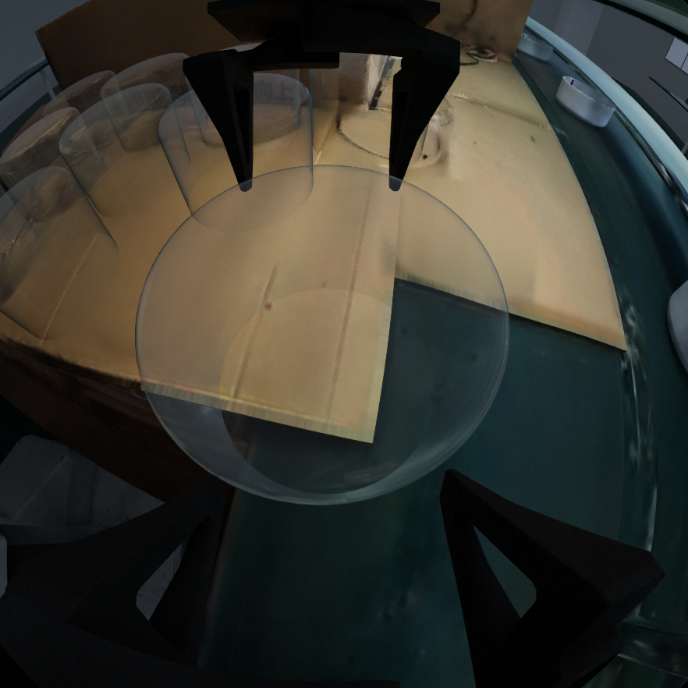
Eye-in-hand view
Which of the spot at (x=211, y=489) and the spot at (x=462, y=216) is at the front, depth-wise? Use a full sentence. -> Weighing the spot at (x=211, y=489) against the spot at (x=462, y=216) for camera distance, the nearer is the spot at (x=211, y=489).
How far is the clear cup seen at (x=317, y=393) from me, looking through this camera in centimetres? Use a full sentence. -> The clear cup seen at (x=317, y=393) has a depth from the camera of 10.3 centimeters.
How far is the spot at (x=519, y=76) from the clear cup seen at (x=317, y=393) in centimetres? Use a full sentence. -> The clear cup seen at (x=317, y=393) lies at a distance from the spot at (x=519, y=76) of about 113.5 centimeters.
